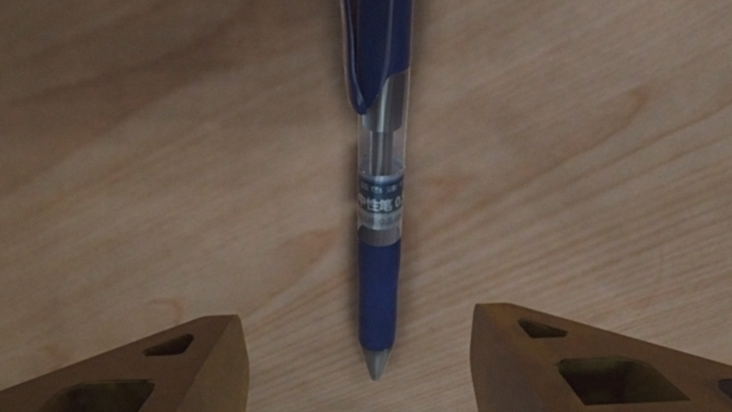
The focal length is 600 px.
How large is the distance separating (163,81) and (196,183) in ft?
0.09

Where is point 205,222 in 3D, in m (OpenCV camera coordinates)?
(-0.041, 0.004, 0.156)

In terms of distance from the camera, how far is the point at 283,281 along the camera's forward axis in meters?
0.17

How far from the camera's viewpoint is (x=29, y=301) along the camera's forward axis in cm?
17.0

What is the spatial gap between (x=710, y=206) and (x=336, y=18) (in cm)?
10.9

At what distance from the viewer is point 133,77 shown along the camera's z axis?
13.3 centimetres

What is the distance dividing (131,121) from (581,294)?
0.424ft

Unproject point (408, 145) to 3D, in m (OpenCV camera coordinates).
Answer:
(0.010, -0.015, 0.144)

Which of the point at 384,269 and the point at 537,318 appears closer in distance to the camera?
the point at 537,318

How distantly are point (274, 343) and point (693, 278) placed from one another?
0.407 ft

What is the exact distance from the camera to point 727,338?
0.611 ft

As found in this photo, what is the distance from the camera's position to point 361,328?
167mm

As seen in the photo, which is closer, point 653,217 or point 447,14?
point 447,14

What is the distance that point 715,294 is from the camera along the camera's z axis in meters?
0.17

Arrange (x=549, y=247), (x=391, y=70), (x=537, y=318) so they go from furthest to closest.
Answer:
(x=549, y=247), (x=391, y=70), (x=537, y=318)

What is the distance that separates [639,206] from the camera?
0.16 m

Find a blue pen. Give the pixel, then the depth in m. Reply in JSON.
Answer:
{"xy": [376, 225], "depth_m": 0.144}

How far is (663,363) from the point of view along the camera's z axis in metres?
0.07
